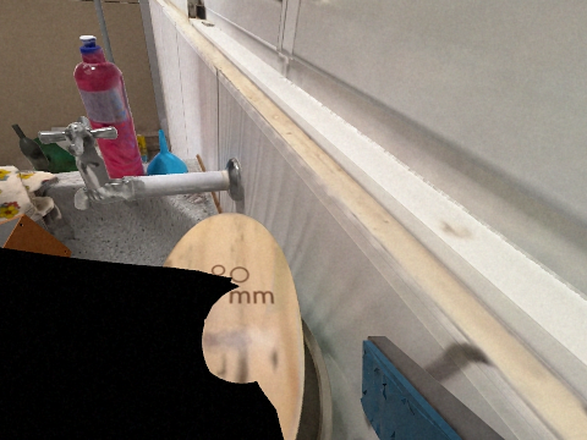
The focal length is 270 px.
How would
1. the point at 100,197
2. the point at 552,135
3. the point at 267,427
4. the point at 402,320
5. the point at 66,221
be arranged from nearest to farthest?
the point at 267,427 < the point at 552,135 < the point at 402,320 < the point at 100,197 < the point at 66,221

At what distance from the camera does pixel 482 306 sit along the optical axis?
115 mm

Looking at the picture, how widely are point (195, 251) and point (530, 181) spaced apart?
142mm

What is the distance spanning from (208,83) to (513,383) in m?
0.404

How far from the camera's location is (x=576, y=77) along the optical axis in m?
0.097

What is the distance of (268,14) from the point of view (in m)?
0.277

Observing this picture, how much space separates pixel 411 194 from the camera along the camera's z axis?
147mm

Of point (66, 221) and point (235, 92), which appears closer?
point (235, 92)

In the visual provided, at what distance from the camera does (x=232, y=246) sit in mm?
147

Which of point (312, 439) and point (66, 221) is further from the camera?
point (66, 221)

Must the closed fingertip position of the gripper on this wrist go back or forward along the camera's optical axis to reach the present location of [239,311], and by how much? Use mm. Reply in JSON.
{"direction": "forward", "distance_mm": 36}

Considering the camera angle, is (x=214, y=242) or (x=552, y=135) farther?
(x=214, y=242)

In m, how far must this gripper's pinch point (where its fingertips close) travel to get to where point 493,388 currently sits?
0.087

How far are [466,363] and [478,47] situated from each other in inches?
4.62

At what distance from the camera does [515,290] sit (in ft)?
0.361

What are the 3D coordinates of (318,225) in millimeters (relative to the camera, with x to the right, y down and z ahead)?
(13, 4, 175)

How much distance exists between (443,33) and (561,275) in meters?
0.107

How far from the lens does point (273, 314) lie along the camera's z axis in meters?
0.122

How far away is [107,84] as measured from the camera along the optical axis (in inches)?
13.05

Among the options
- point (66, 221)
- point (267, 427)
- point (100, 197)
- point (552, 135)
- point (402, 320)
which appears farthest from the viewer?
point (66, 221)

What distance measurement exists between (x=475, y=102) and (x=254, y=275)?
4.70 inches

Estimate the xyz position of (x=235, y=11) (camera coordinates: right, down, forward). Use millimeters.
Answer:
(-81, -276, 354)

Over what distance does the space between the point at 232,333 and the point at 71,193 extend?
1.620 ft

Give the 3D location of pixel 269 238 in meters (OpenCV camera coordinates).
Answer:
(-0.015, 0.011, 0.156)

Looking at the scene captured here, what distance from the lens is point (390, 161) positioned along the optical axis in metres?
0.170

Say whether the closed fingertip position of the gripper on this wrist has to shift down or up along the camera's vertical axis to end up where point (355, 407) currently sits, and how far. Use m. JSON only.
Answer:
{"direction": "down", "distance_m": 0.068}

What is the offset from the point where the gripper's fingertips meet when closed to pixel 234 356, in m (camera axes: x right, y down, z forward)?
(-0.001, 0.005, 0.022)
